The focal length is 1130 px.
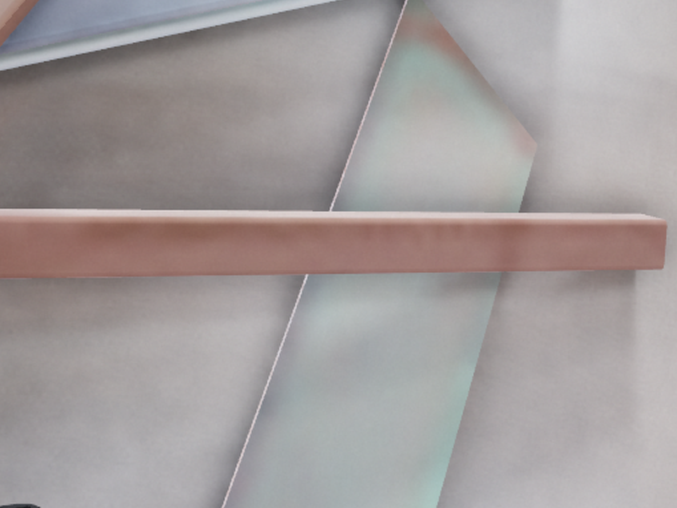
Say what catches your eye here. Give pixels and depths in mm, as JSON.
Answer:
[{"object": "pale flat panel", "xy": [406, 338], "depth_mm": 272}, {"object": "thin batten", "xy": [411, 237], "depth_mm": 253}]

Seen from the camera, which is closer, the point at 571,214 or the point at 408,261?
the point at 408,261

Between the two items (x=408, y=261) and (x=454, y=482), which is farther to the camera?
(x=454, y=482)

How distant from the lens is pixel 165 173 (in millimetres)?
272

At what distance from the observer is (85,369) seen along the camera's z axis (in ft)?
0.88

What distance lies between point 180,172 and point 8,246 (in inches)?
2.13

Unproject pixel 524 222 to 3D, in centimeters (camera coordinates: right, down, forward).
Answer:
(4.4, -0.7, 26.1)

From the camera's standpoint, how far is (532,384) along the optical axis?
0.28 meters

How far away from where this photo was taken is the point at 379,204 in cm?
27.3

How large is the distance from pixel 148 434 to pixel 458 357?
75mm

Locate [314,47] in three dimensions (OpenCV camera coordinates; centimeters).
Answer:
(-0.6, -5.1, 27.9)

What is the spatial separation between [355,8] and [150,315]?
90 mm

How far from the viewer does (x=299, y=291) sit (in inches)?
10.82

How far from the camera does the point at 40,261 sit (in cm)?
23.2

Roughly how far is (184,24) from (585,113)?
0.340 ft

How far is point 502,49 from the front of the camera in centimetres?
28.5

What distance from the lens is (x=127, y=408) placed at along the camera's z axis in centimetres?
26.8
